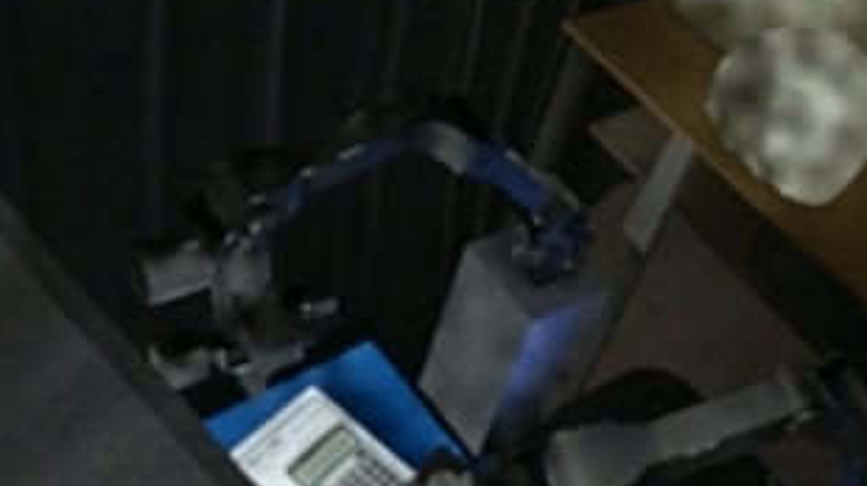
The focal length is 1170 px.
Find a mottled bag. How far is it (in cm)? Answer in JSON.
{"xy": [820, 107], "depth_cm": 161.4}
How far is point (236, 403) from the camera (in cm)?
127.1
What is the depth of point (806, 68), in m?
1.622
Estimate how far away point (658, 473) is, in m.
0.944
